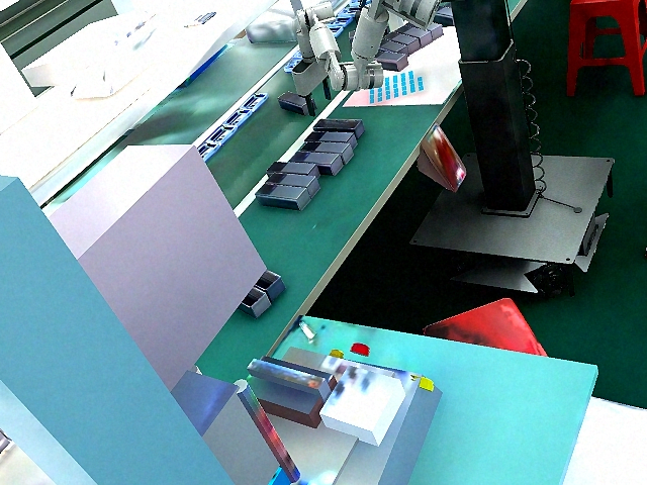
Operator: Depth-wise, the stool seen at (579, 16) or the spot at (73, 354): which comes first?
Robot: the spot at (73, 354)
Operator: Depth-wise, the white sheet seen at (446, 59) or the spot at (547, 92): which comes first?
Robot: the white sheet seen at (446, 59)
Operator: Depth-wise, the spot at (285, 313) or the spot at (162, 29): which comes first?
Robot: the spot at (285, 313)
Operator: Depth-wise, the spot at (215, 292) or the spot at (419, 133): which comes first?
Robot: the spot at (215, 292)
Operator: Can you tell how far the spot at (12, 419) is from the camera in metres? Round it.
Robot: 0.7 metres
